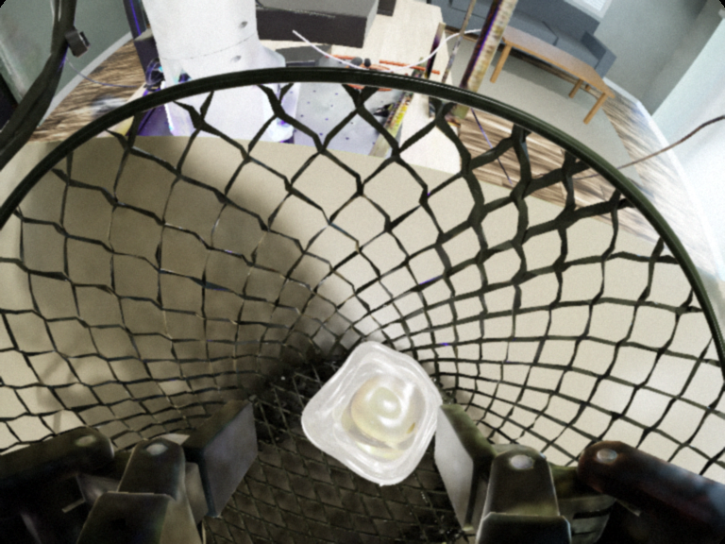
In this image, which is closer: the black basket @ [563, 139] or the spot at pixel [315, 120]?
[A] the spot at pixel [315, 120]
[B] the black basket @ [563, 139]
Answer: B
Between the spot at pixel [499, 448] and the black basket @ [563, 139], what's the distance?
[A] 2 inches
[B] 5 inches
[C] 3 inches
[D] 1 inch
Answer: C
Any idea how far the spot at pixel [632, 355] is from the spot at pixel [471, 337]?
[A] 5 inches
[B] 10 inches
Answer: A
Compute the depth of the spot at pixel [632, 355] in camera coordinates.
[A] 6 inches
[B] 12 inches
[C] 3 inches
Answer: A
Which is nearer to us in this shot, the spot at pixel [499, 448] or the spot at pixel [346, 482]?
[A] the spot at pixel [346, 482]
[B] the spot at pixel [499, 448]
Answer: B
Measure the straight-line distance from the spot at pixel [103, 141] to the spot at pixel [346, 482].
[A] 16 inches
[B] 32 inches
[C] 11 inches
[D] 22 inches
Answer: C
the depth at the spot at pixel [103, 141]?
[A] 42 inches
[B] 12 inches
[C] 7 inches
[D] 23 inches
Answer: C
